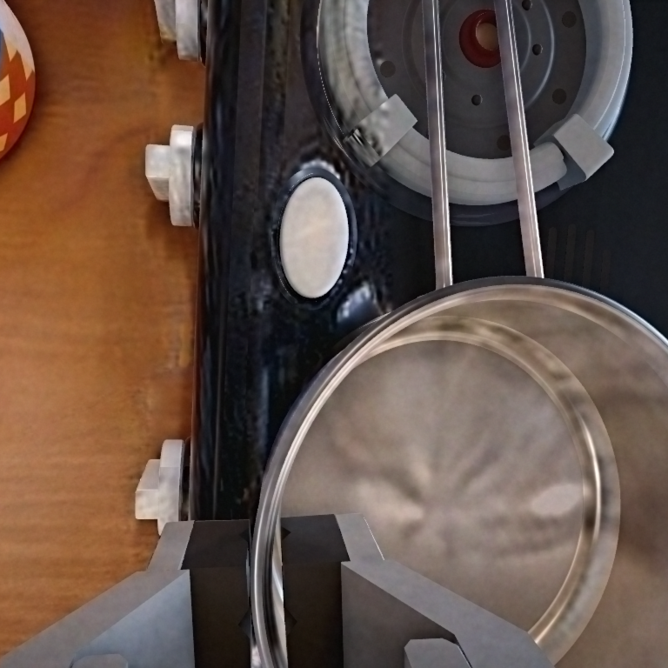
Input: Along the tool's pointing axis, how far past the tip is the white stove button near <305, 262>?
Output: Approx. 3 cm.
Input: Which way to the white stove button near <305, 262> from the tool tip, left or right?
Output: right
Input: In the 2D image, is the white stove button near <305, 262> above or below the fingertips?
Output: Above.
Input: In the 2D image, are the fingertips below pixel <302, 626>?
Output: No.
